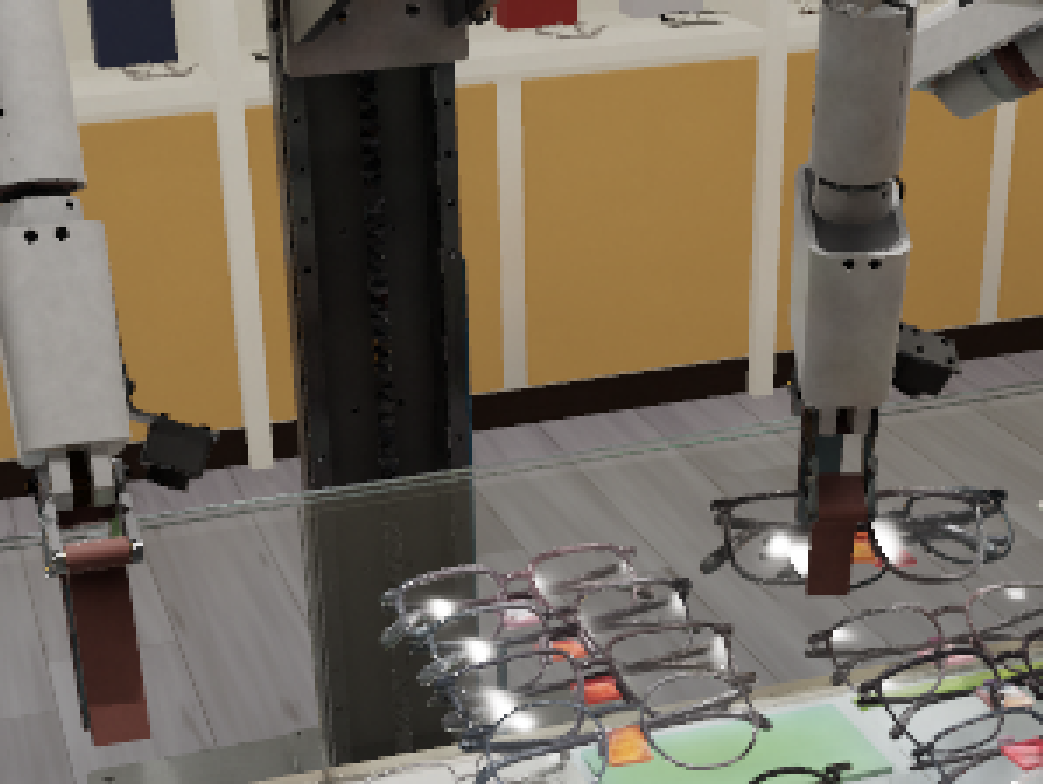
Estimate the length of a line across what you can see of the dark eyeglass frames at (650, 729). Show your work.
Real size ≈ 13.1 cm
Edge pixels: (487, 764), (755, 707)
Apparent size = √((755 - 487)² + (764 - 707)²) = 274 px
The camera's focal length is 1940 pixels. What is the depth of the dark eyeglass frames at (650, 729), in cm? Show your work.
Distance = focal length · real size / apparent size = 1940 · 13.1 / 274 = 92.8 cm
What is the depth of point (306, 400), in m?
1.592
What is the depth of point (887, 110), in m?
0.815
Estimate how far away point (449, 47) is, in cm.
146.0
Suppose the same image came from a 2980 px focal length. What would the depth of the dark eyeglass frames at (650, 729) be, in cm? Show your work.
Distance = focal length · real size / apparent size = 2980 · 13.1 / 274 = 142.5 cm
